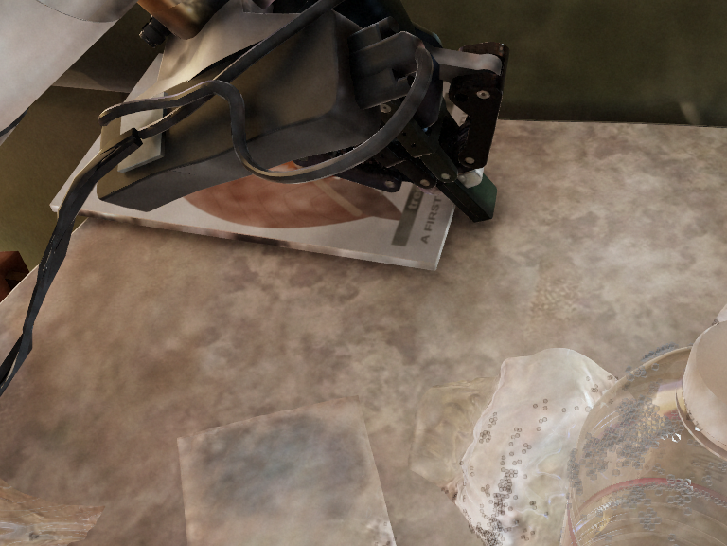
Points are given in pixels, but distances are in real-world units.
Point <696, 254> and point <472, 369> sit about 13.3cm from each other.
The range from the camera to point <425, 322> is 44.1cm.
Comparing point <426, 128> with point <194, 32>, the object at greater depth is point <426, 128>.
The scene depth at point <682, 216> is 47.3cm.
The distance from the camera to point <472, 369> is 42.0cm.
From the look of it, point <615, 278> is 44.9cm from the camera.
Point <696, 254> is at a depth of 45.4cm.
